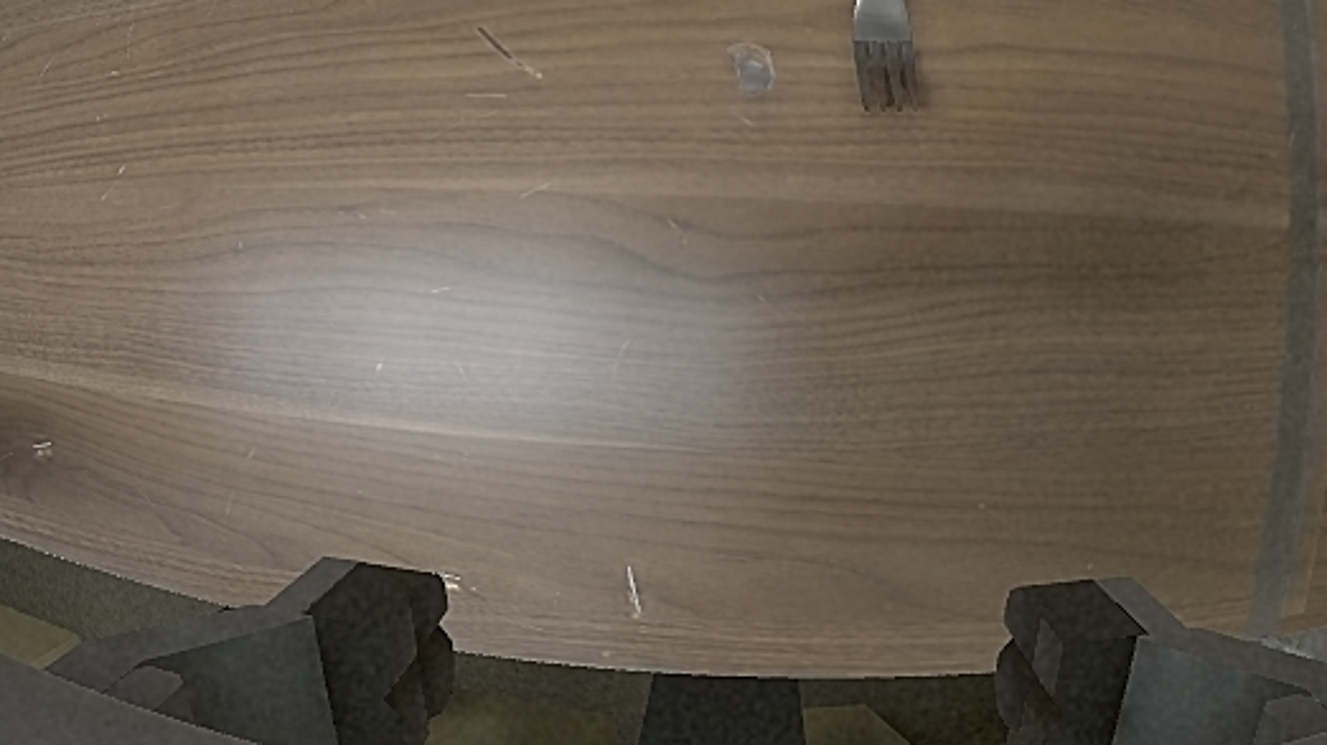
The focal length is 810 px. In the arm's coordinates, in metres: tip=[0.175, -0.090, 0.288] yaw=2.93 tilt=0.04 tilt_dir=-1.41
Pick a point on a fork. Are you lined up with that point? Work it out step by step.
Fork: pixel (891, 19)
Going straight down, the gripper lands at: (743, 358)
Gap right in the image ~ 0.057 m
Gap up in the image ~ 0.143 m
Image right, in the arm's axes = (cos(yaw), sin(yaw)) = (cos(2.93), sin(2.93)) = (-0.978, 0.210)
Image up, in the arm's axes = (-sin(yaw), cos(yaw)) = (-0.210, -0.978)
Move = gap right * image right + gap up * image up = 0.057 * (-0.978, 0.210) + 0.143 * (-0.210, -0.978) = (-0.086, -0.128) m
New position = tip + move = (0.175, -0.090) + (-0.086, -0.128) = (0.089, -0.218) m
Distance to move = sqrt((-0.086)**2 + (-0.128)**2) = 0.154 m
Lined up (within 0.02 m)? 0.154 >= 0.02, so no
